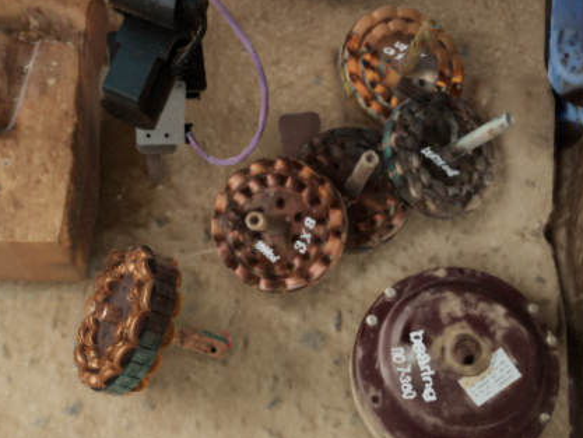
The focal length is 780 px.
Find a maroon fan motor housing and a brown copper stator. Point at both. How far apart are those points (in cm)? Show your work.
Maroon fan motor housing: at (476, 363), depth ≈ 88.4 cm
Brown copper stator: at (271, 212), depth ≈ 93.8 cm
Gap across the image ≈ 29.7 cm
Depth gap = 93.8 − 88.4 = 5.4 cm
Straight-line distance = √(gap across the image² + depth gap²) = √(29.7² + 5.4²) = 30.2 cm
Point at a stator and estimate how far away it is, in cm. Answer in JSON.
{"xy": [151, 286], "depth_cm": 79.8}
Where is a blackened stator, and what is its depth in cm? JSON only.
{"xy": [453, 172], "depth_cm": 100.0}
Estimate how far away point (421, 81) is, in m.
1.051
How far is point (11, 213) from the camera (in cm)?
82.9
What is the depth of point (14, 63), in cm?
89.3
